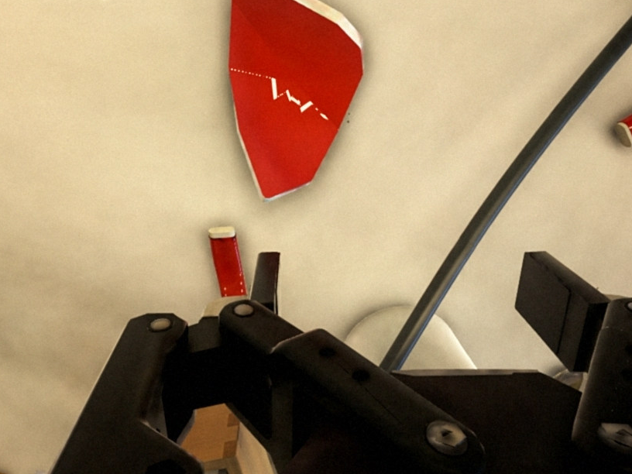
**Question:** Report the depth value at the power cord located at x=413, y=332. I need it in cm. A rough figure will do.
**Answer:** 21 centimetres

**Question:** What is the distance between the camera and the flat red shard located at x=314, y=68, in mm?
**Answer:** 256 millimetres

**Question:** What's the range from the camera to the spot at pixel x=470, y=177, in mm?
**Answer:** 288 millimetres

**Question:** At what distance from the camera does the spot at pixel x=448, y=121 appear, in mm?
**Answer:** 276 millimetres

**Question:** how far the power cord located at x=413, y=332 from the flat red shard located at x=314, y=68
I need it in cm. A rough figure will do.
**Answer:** 14 centimetres

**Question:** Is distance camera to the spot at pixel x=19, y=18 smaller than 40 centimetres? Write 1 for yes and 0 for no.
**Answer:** 1

